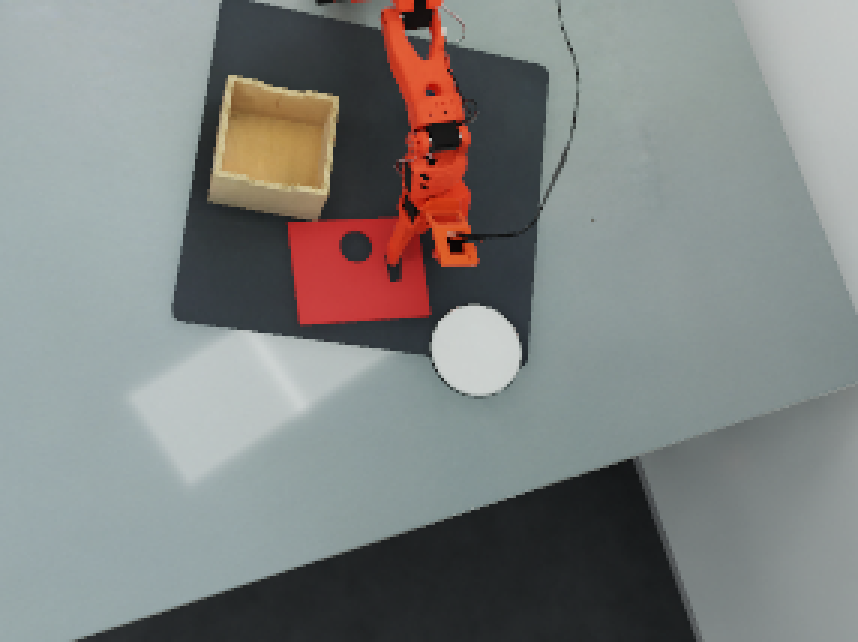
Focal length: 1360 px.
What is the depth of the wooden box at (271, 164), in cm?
150.6
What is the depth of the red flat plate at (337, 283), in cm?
157.2
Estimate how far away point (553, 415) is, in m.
1.557
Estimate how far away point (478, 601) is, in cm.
225.4
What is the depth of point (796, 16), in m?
1.671
